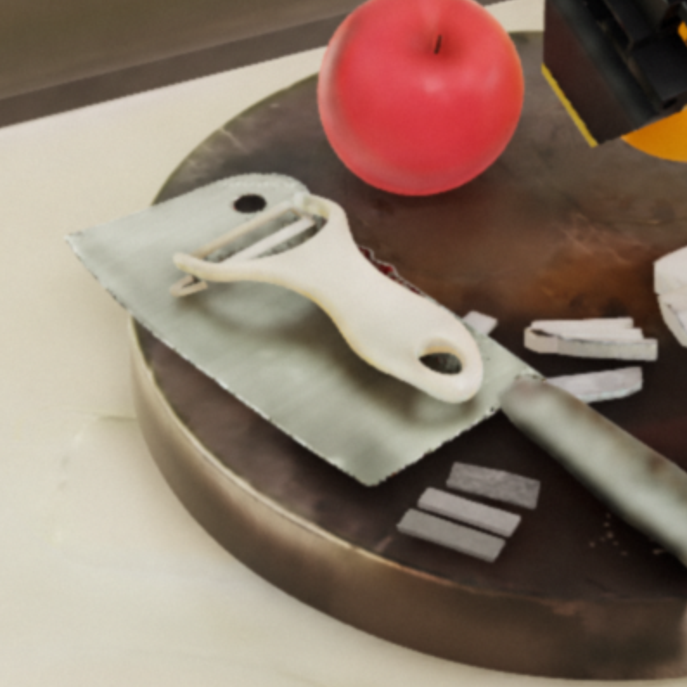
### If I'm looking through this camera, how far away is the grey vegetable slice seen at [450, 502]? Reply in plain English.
From the viewpoint of this photo, the grey vegetable slice seen at [450, 502] is 95.1 centimetres away.

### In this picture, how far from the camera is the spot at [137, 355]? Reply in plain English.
The depth of the spot at [137, 355] is 101.2 centimetres.

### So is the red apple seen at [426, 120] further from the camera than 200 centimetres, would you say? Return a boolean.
false

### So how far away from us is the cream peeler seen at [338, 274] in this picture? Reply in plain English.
The cream peeler seen at [338, 274] has a depth from the camera of 100.8 centimetres.

